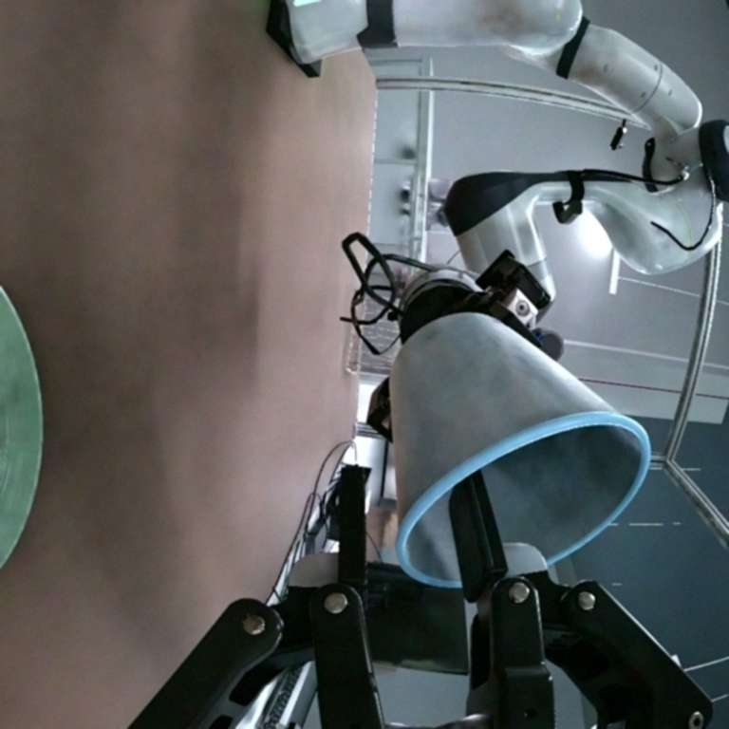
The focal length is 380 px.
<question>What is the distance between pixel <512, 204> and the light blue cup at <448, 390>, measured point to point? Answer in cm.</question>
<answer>Looks like 30.8 cm.</answer>
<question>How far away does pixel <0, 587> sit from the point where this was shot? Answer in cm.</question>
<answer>About 13.4 cm.</answer>
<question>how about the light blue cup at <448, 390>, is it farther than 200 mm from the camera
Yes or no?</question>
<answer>no</answer>
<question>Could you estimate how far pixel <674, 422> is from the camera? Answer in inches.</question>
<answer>Depth: 40.8 in.</answer>
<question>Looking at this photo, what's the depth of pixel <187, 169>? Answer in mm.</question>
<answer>303 mm or so.</answer>
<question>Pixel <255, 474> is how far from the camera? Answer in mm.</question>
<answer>I'd estimate 547 mm.</answer>
